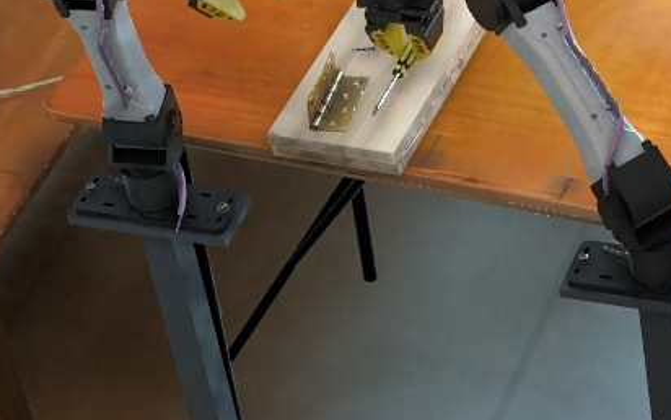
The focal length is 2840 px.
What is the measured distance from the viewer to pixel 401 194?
14.686 feet

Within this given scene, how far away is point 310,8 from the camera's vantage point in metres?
3.644

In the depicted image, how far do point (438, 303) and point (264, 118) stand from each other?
86.3cm

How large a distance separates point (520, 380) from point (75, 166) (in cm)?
91.5

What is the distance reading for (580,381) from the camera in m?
4.114

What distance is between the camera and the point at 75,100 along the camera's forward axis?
3587mm

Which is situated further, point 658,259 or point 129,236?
point 129,236

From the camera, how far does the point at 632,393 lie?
4.083 m

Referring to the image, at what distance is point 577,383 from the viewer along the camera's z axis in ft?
13.494

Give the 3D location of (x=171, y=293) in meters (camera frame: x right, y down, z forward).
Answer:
(-0.199, 0.102, 3.446)

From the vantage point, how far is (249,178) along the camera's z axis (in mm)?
4556

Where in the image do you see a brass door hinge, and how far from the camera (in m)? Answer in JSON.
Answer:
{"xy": [334, 93], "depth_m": 3.438}

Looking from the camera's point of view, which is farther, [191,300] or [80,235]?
[80,235]

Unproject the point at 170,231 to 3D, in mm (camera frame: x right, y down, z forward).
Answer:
(-195, 26, 3340)

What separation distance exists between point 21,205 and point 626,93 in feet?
2.810

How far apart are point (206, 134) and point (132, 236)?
1.025 m

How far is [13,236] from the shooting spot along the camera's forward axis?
14.855 feet

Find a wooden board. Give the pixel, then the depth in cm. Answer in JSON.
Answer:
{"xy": [448, 85], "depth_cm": 346.0}
